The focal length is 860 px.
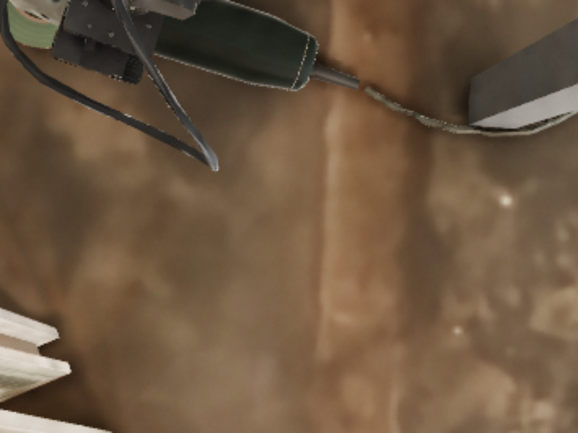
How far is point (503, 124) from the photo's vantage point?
736 millimetres

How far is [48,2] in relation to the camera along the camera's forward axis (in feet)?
2.188

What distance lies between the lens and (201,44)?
688mm

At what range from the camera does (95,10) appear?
1.932ft

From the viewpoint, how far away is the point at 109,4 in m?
0.577

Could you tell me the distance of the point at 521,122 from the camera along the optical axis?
2.353ft

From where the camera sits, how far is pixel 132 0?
455 millimetres

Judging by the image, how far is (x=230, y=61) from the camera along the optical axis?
2.284 feet

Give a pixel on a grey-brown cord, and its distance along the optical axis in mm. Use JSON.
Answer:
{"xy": [438, 124], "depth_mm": 749}

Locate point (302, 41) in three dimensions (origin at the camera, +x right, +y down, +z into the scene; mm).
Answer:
(11, -146, 705)
